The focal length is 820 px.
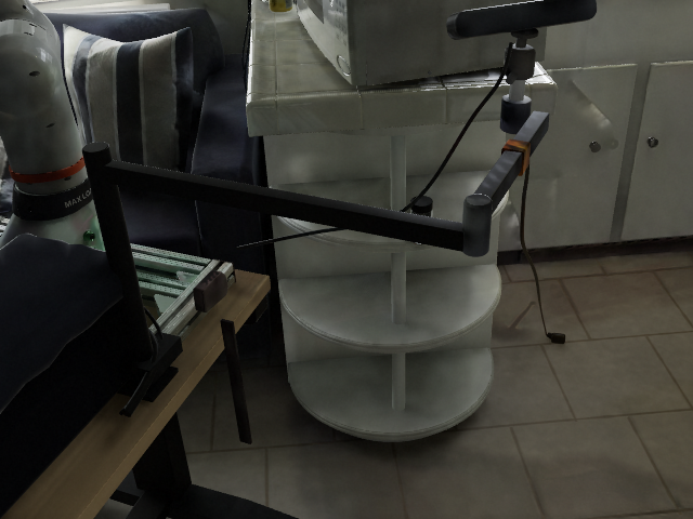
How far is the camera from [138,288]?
106.8cm

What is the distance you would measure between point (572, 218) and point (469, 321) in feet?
2.815

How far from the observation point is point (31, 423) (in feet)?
3.204

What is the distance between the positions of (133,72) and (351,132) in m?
0.881

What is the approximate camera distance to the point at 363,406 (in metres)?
2.030

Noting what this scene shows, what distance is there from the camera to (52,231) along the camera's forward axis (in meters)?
1.229

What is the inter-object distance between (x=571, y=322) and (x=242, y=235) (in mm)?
1008

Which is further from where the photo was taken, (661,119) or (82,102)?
(661,119)

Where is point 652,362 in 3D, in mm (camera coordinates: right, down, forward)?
(838, 283, 2234)

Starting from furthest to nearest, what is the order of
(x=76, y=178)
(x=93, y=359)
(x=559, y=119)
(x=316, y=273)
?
(x=559, y=119) > (x=316, y=273) > (x=76, y=178) > (x=93, y=359)

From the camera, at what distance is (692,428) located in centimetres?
202.3

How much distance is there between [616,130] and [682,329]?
0.610 meters

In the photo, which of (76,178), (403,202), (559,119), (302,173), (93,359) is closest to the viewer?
(93,359)

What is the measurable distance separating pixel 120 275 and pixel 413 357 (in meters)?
1.253

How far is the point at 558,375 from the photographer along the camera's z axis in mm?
2203

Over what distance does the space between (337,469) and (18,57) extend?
124.8 centimetres

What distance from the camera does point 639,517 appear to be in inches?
71.08

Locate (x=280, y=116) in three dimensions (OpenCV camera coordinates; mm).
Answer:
(-119, -260, 1476)

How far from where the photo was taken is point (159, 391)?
1138mm

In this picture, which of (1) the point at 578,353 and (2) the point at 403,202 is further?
(1) the point at 578,353

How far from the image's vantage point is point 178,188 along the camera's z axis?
3.045 ft

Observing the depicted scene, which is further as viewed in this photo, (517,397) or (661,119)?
(661,119)

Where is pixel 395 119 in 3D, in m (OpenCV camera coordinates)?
(0.090, -0.257, 1.497)
